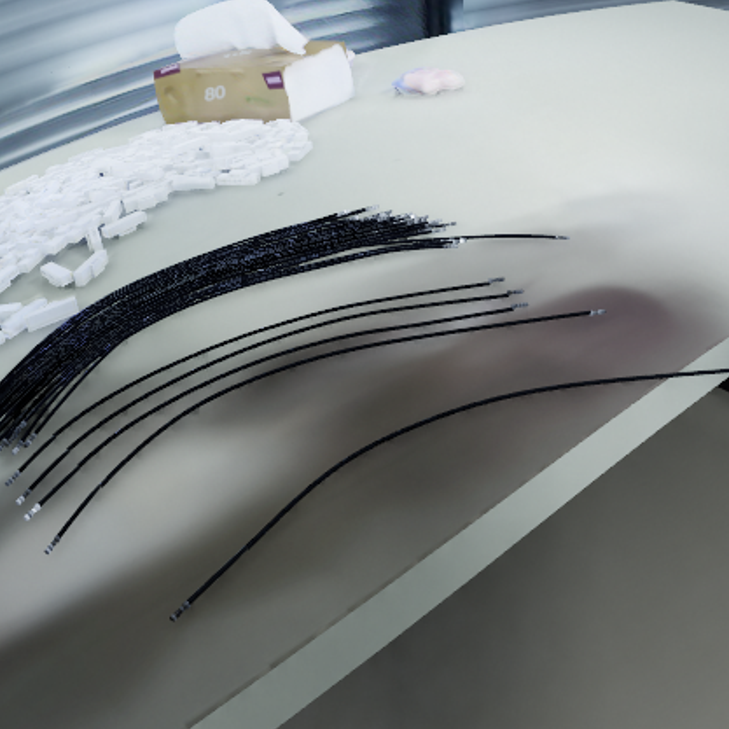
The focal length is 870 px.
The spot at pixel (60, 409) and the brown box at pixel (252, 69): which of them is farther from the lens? brown box at pixel (252, 69)
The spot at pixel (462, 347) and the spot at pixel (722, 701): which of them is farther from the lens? spot at pixel (722, 701)
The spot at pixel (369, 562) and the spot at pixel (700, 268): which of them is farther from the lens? spot at pixel (700, 268)
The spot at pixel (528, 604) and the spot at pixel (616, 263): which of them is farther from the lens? spot at pixel (528, 604)
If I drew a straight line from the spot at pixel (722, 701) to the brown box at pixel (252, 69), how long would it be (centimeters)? 92.2
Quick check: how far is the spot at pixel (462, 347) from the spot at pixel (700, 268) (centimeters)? 14.0
